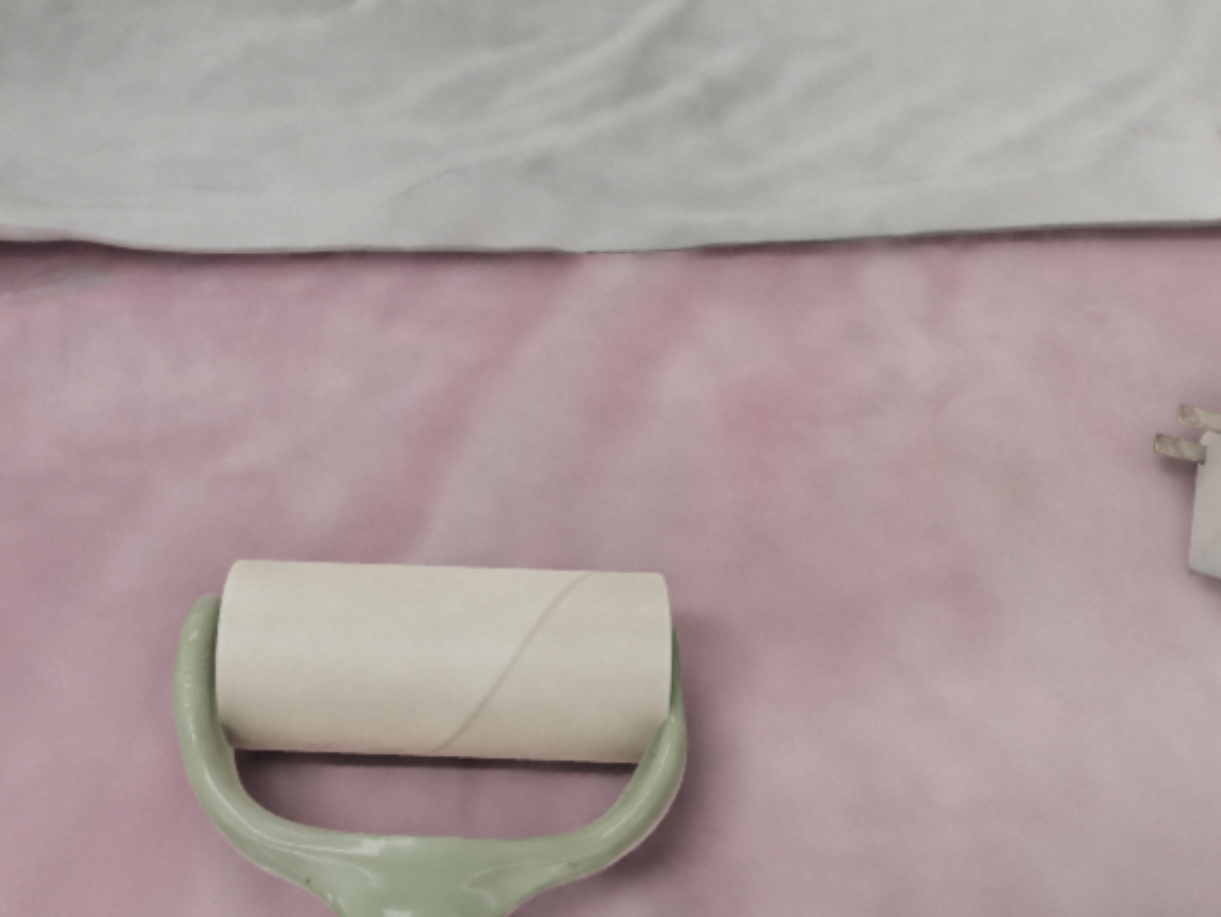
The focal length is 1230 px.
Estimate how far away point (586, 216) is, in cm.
38.9
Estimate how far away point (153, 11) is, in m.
0.441
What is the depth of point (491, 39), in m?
0.435
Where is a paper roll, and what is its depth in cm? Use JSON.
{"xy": [579, 677], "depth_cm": 26.4}
